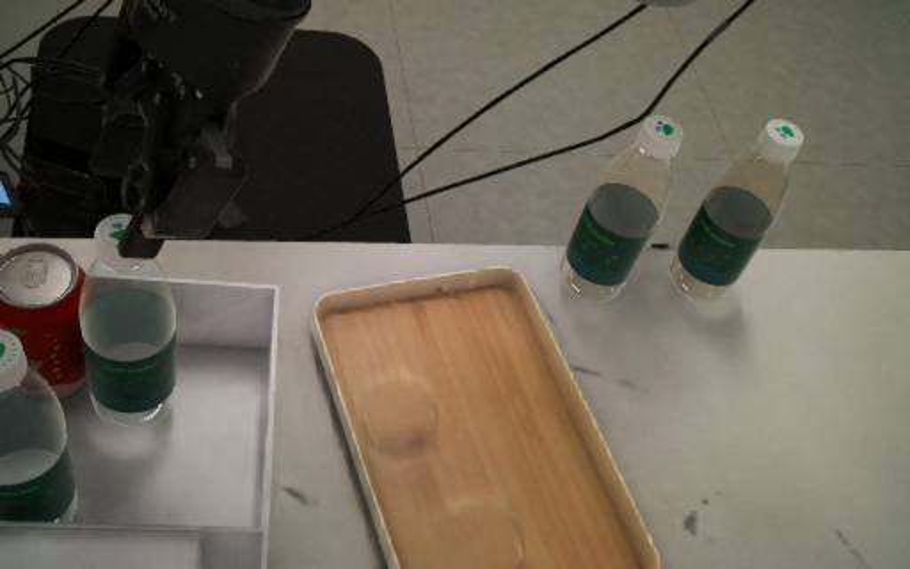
Input: Could you tell me the width of the water bottle near (637, 208), in centimeters? Answer in JSON.
Output: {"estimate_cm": 6.0}
Input: Straight-line distance, the water bottle near (637, 208) to the wooden tray near (464, 454), in centimeters? Answer in JSON.
Output: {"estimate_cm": 23.4}
